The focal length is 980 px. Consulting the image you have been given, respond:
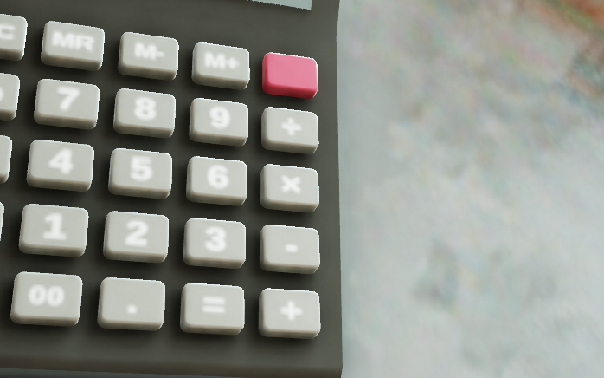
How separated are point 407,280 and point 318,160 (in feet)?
0.148

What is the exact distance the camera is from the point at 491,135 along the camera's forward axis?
1.063ft

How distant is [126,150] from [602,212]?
0.524ft

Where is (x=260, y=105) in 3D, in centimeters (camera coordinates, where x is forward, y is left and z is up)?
(28.1, 1.2, 2.4)

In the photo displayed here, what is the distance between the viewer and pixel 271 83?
280 mm

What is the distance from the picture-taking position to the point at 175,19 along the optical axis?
0.283m

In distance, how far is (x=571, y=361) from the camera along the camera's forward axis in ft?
0.965

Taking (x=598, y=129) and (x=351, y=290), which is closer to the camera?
(x=351, y=290)

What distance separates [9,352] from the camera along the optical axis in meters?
0.239

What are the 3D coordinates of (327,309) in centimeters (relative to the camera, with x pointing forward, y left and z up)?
(26.5, -0.7, -3.2)

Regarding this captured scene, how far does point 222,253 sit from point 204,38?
0.066 m

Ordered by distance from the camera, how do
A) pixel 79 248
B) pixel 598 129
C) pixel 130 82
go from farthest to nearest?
pixel 598 129, pixel 130 82, pixel 79 248

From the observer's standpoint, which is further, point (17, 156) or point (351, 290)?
point (351, 290)

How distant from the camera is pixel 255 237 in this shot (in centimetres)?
26.7

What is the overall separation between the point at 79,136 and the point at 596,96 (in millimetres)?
185

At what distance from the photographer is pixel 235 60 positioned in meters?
0.280

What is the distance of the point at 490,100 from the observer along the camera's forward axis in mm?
331
